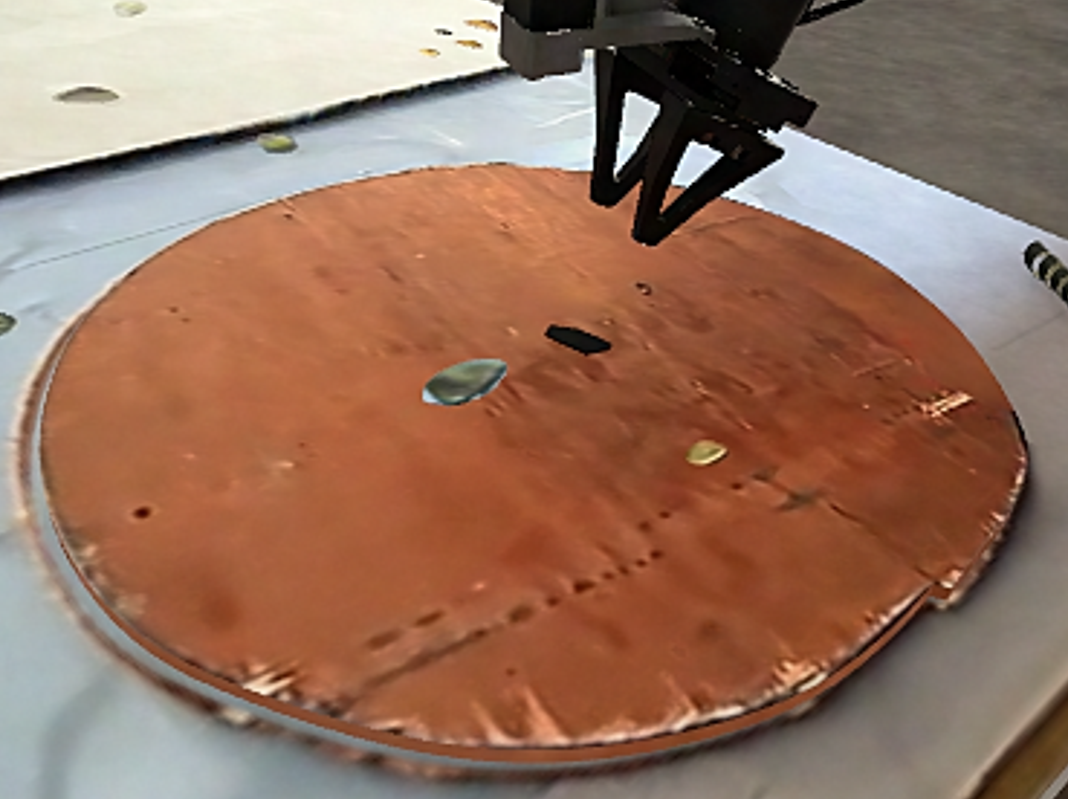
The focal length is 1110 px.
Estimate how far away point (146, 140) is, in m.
0.757
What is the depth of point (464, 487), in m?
0.481
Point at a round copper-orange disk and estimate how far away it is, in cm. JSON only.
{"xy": [484, 534], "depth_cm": 45.7}
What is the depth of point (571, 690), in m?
0.393
